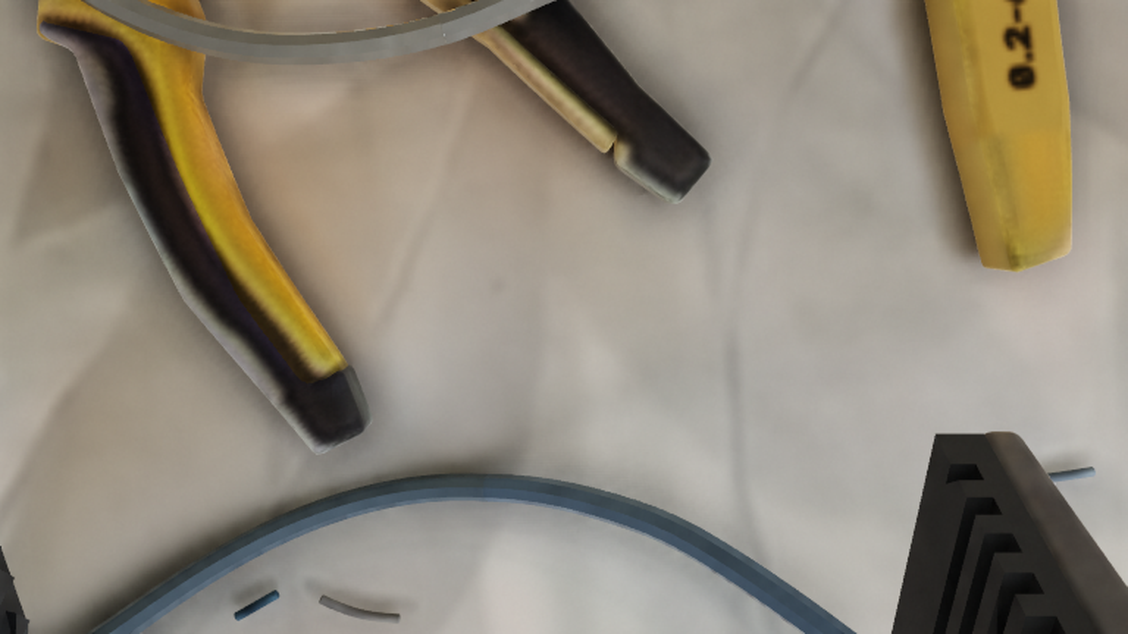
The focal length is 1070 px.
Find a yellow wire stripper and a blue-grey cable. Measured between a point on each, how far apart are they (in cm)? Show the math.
Yellow wire stripper: pixel (993, 147), depth ~ 16.5 cm
Blue-grey cable: pixel (597, 501), depth ~ 17.3 cm
Gap in the image plane ~ 8.3 cm
Depth gap = 17.3 - 16.5 = 0.8 cm
Straight-line distance = sqrt(gap in the image plane**2 + depth gap**2) = sqrt(8.3**2 + 0.8**2) = 8.3 cm
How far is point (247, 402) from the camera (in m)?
0.187
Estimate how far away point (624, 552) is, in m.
0.192
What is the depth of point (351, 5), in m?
0.177
